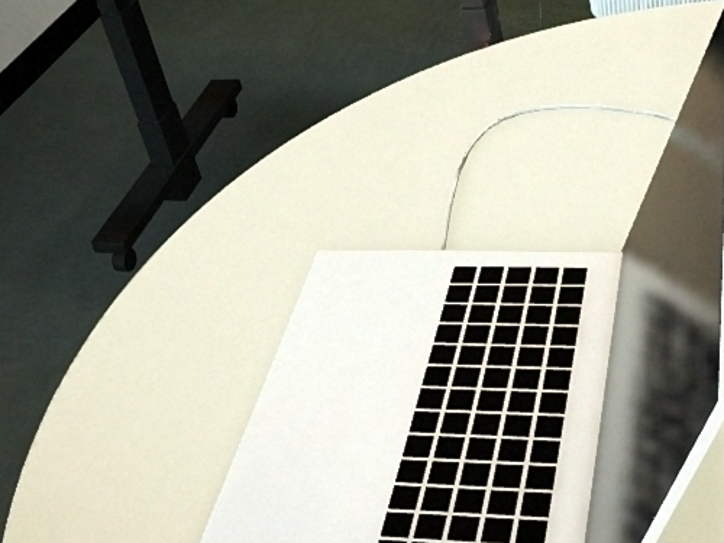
[INFO] distance from camera to the laptop near (592, 406): 73.3 cm
[INFO] distance from camera to the surface at (148, 396): 83.9 cm
[INFO] distance from camera to the surface at (394, 414): 76.2 cm
[INFO] distance from camera to the surface at (245, 186): 99.2 cm
[INFO] distance from camera to the surface at (351, 254): 88.1 cm
[INFO] distance from camera to the surface at (607, 284): 80.4 cm
